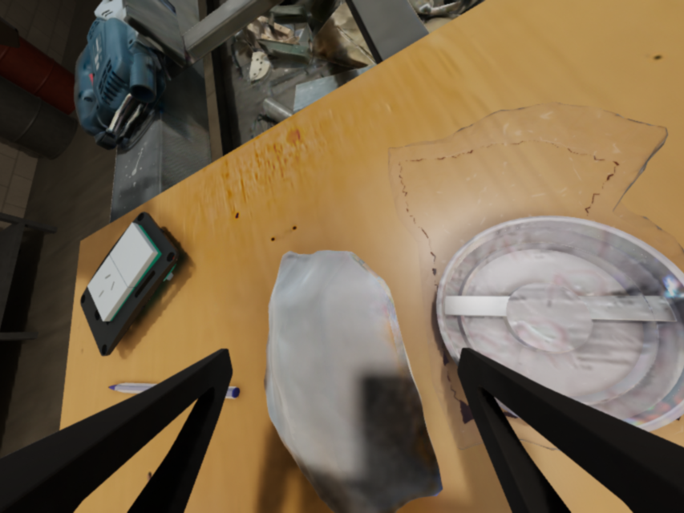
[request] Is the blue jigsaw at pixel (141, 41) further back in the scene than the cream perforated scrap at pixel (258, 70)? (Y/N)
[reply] N
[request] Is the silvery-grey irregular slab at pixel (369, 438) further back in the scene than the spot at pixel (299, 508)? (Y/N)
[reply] N
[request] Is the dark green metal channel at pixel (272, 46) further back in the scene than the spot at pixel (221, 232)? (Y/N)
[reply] Y
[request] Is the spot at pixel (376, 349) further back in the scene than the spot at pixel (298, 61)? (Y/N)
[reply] N
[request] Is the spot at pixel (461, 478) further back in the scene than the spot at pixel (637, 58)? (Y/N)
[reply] N
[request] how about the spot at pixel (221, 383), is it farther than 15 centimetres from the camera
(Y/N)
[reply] N
